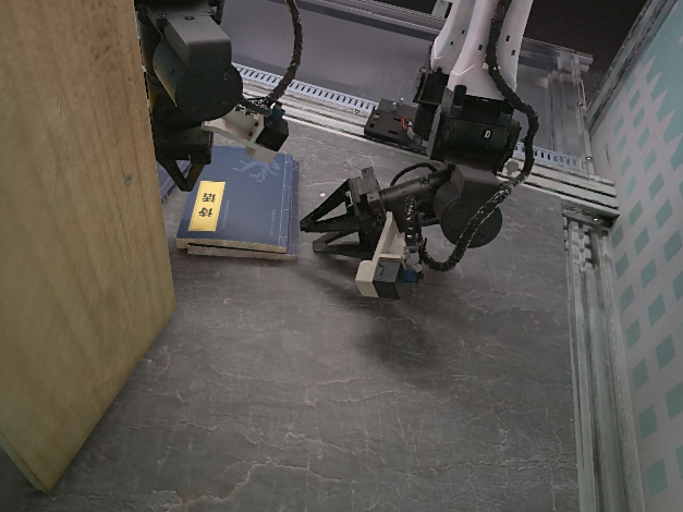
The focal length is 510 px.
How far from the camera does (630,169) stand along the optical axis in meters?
0.79

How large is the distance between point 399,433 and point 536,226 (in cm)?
39.1

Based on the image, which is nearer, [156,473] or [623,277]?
[156,473]

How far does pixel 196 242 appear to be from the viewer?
0.59 meters

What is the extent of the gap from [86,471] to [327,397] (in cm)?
21.9

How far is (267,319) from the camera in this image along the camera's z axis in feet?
1.83

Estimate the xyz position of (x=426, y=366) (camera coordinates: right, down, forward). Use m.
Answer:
(0.090, 0.117, 0.548)

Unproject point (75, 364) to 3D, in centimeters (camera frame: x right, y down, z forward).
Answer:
(-20.5, 8.3, 38.8)

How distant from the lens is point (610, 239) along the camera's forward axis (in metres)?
0.79

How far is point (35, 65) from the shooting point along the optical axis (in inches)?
10.03

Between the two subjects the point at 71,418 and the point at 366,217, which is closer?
the point at 71,418

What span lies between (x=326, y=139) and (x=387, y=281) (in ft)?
1.17

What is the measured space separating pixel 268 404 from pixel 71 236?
0.25 m

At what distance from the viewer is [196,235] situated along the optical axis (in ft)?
1.95

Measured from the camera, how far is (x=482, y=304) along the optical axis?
2.031 ft

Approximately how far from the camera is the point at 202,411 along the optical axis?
0.48m

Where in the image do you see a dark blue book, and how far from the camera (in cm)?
[292, 236], 63.3 cm

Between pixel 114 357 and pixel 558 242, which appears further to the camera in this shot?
pixel 558 242
